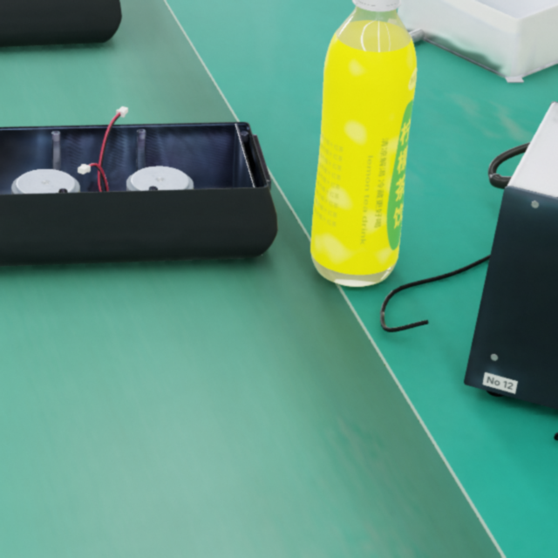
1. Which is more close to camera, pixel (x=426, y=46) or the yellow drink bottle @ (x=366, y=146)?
That would be the yellow drink bottle @ (x=366, y=146).
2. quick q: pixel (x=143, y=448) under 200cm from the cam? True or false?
true
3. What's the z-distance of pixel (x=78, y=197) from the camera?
The camera is 126cm from pixel (x=78, y=197).
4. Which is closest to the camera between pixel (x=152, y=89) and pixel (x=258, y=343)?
That's pixel (x=258, y=343).
